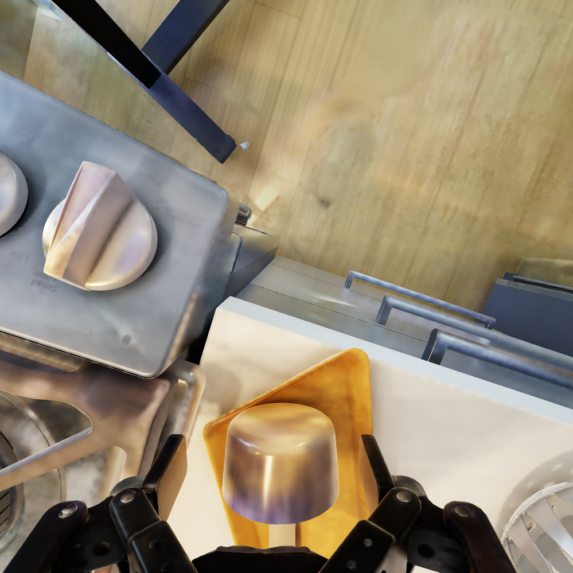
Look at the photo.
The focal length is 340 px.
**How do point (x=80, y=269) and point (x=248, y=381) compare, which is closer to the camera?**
point (x=80, y=269)

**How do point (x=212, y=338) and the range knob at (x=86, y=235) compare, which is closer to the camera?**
the range knob at (x=86, y=235)

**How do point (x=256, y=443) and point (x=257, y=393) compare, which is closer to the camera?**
point (x=256, y=443)

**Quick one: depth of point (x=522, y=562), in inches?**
8.1 in

